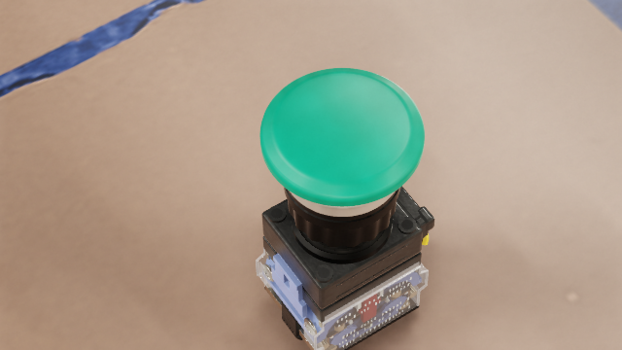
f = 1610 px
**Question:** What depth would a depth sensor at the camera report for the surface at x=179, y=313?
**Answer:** 43.9 cm

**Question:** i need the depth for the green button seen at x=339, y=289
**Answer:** 40.0 cm

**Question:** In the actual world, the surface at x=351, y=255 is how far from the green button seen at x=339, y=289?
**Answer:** 1.0 cm

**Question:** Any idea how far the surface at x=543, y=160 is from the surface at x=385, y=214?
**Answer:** 9.5 cm

